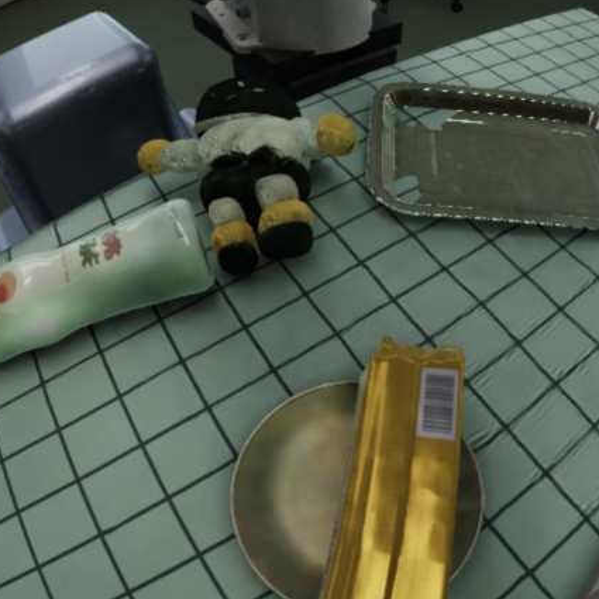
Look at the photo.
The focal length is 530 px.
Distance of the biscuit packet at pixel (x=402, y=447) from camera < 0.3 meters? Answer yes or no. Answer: Yes
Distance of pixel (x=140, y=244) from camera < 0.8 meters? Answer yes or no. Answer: Yes
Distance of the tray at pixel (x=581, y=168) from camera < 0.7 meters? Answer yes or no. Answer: Yes
